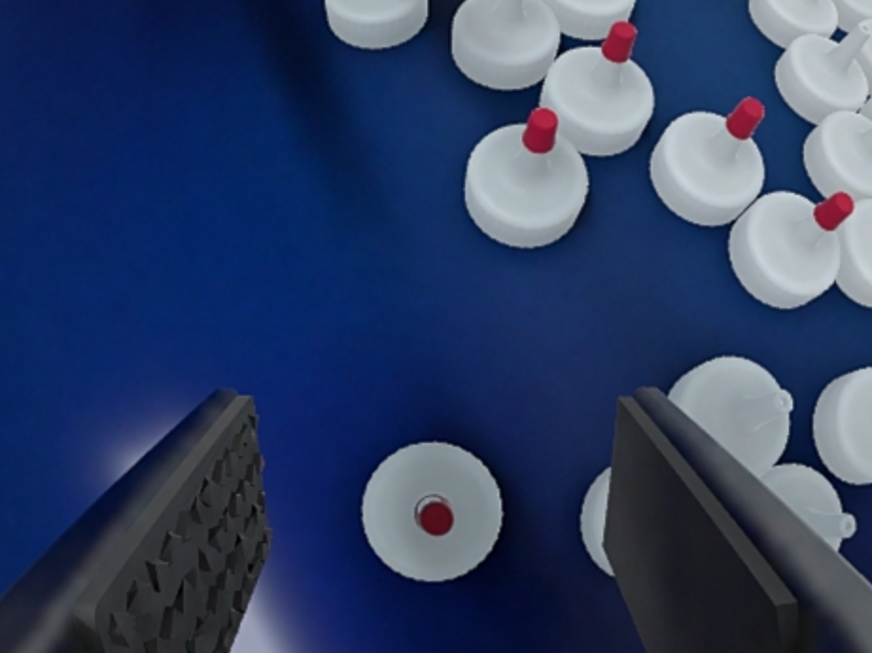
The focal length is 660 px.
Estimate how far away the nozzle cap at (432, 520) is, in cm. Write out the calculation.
Real size ≈ 3.2 cm
Edges: (432, 443), (432, 580)
Size in pixels = 580 - 443 = 137 px
Depth = focal length × real size / size in pixels = 660 × 3.2 / 137 = 15.4 cm
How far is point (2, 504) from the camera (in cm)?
15.9
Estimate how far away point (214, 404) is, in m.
0.081
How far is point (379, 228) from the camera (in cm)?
18.0
